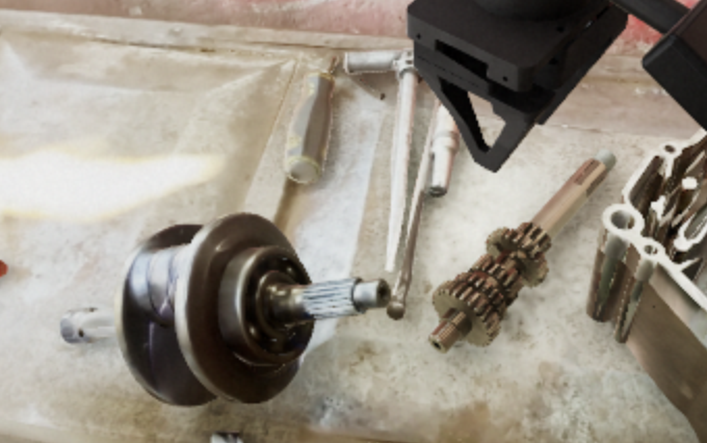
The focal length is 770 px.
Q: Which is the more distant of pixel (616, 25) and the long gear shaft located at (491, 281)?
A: the long gear shaft located at (491, 281)
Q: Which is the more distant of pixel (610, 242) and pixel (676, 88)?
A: pixel (610, 242)
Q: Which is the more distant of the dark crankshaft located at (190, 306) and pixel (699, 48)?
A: the dark crankshaft located at (190, 306)
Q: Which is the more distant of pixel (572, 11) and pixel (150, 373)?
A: pixel (150, 373)
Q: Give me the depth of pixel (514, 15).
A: 319 millimeters
